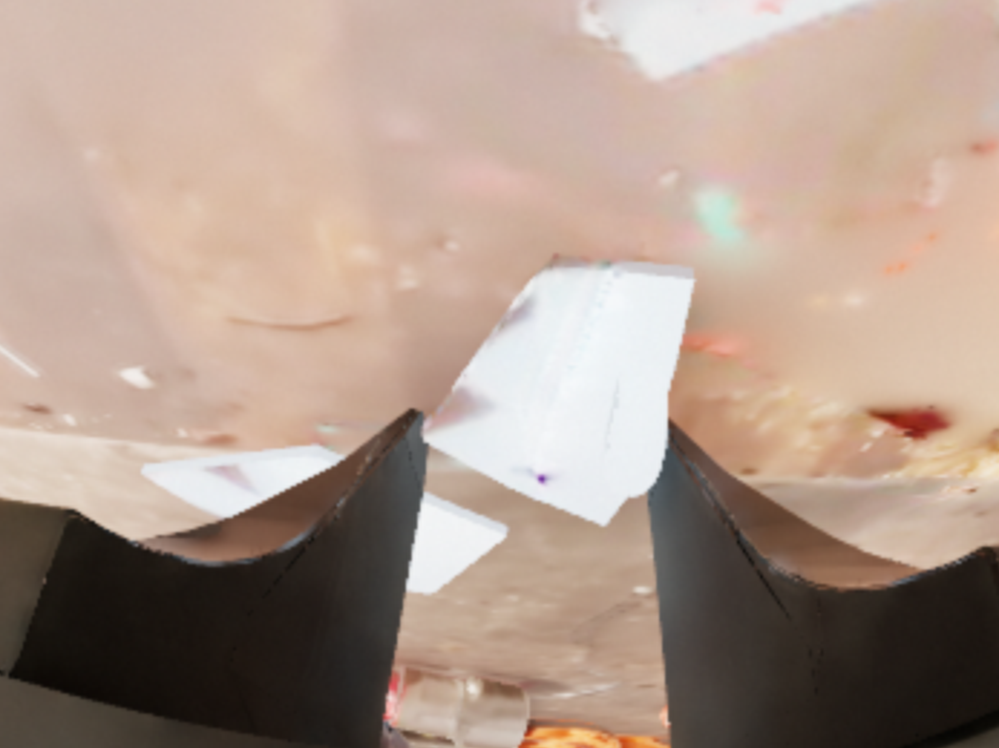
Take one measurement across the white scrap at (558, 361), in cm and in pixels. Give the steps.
Real span ≈ 3.3 cm
Edges: (490, 335), (667, 404)
Span in pixels = √((667 − 490)² + (404 − 335)²) = 190 px
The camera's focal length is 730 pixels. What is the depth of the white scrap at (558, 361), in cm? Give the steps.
Distance = focal length × real span ÷ span in pixels = 730 × 3.3 ÷ 190 = 12.7 cm
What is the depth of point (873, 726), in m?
0.047
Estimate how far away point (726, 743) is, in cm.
8.5
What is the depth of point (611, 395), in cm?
13.3
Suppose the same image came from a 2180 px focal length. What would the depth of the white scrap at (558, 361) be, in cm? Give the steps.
Distance = focal length × real span ÷ span in pixels = 2180 × 3.3 ÷ 190 = 37.9 cm
